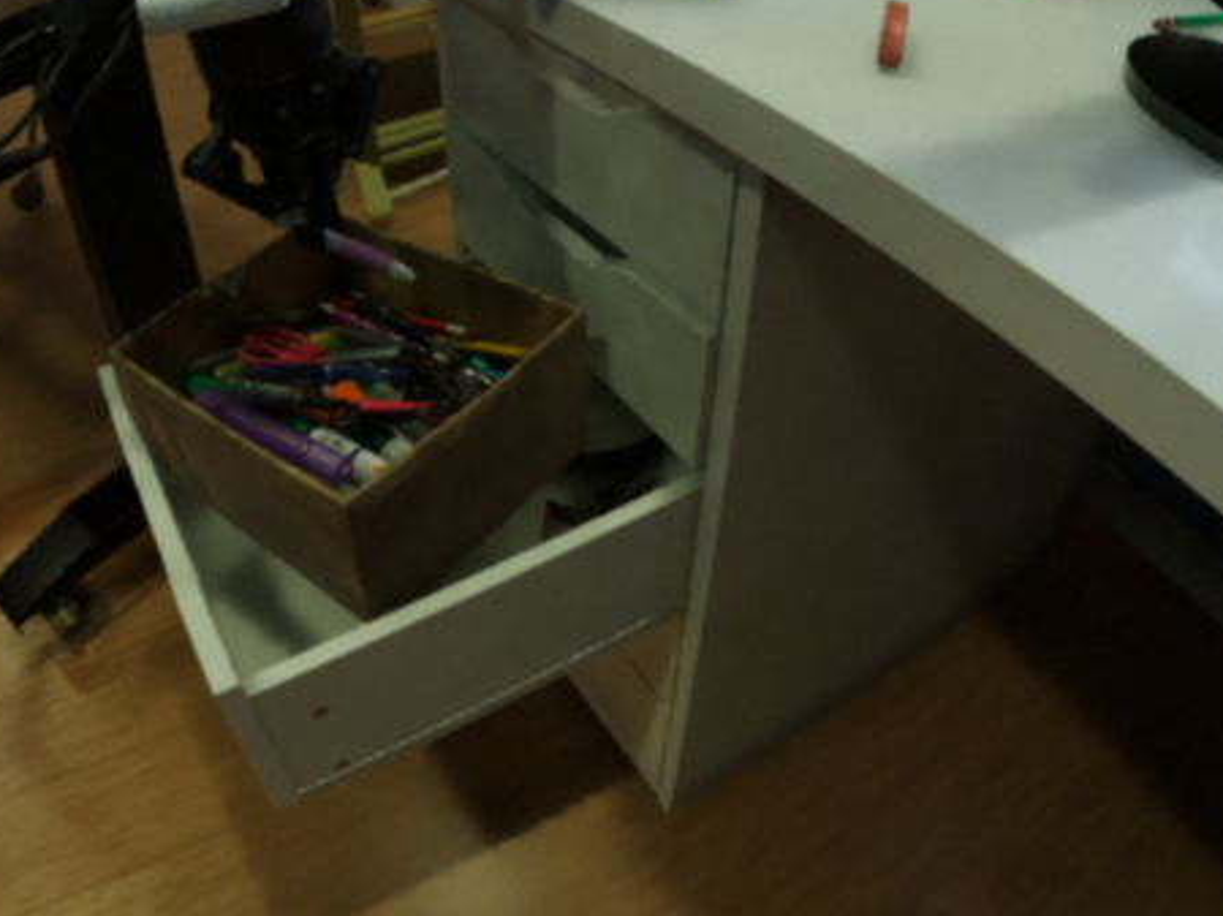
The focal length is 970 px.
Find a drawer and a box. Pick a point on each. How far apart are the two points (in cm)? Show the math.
Drawer: pixel (672, 183), depth ≈ 50.0 cm
Box: pixel (373, 569), depth ≈ 51.2 cm
Gap in the image plane ≈ 26.0 cm
Depth gap = 51.2 - 50.0 = 1.2 cm
Distance = √(gap in the image plane² + depth gap²) = √(26.0² + 1.2²) = 26.0 cm
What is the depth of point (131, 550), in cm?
115.7
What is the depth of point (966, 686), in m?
1.003
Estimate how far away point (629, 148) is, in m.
0.522
